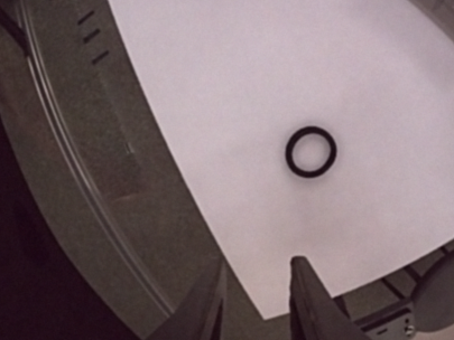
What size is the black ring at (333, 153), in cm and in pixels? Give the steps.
Actual size ≈ 4.7 cm
Opposite edges: (291, 170), (329, 133)
Size in the image = √((329 − 291)² + (170 − 133)²) = 53 px
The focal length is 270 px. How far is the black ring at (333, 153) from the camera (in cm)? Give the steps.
Distance = focal length × actual size ÷ size in the image = 270 × 4.7 ÷ 53 = 23.9 cm
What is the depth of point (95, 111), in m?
0.881
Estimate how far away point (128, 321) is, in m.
1.099
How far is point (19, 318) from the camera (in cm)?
60.0
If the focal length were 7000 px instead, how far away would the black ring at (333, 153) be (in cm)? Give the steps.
Distance = focal length × actual size ÷ size in the image = 7000 × 4.7 ÷ 53 = 620.8 cm
